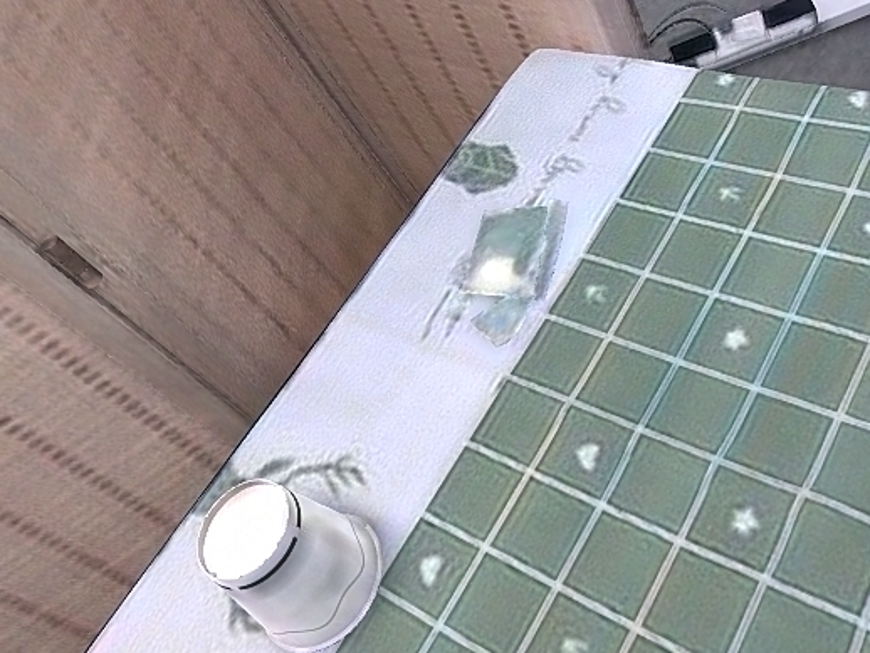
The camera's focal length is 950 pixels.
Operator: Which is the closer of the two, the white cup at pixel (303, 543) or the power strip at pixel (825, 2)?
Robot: That would be the white cup.
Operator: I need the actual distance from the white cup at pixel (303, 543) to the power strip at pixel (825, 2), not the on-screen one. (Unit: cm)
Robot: I'd say 156.1 centimeters.
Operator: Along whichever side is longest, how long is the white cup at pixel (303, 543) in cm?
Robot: Estimated 10.3 centimeters.
